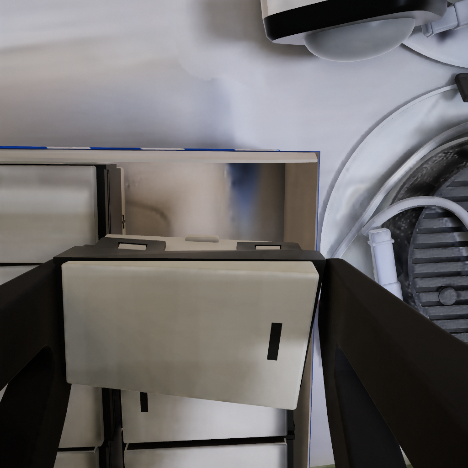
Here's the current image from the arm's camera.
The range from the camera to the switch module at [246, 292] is 7.3 cm.
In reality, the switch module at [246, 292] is 3.7 cm wide.
